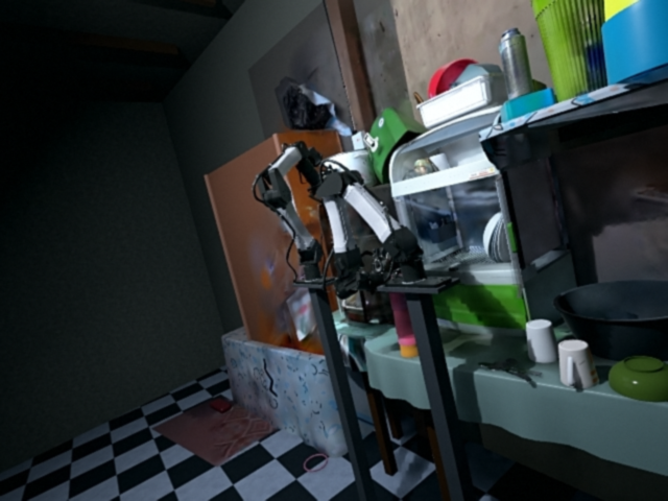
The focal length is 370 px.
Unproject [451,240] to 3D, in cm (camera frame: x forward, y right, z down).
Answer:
(170.2, 53.5, -4.5)

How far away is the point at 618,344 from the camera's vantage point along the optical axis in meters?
0.934

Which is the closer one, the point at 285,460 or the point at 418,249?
the point at 418,249

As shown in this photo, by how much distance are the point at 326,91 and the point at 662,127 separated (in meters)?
1.653

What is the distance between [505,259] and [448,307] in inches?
10.79

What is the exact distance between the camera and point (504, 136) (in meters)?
1.132

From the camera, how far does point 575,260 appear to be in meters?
1.374

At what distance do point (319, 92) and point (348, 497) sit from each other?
7.364 feet

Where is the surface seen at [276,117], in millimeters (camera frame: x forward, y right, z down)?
(2660, -412, -947)

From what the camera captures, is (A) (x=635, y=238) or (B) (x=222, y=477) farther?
(B) (x=222, y=477)

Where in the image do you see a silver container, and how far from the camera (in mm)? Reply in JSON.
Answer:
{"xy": [520, 75], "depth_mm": 1015}

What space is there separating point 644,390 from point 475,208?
3.144 ft

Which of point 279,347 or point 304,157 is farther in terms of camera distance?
point 279,347

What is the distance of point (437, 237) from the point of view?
1583 mm

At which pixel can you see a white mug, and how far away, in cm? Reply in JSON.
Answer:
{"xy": [547, 342], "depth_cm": 103.4}

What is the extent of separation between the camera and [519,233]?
1210mm

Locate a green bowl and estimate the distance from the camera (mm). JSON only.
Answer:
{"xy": [630, 375], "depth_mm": 823}

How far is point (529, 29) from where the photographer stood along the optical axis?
51.50 inches

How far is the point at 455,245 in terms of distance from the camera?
5.602ft

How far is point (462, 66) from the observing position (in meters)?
1.466
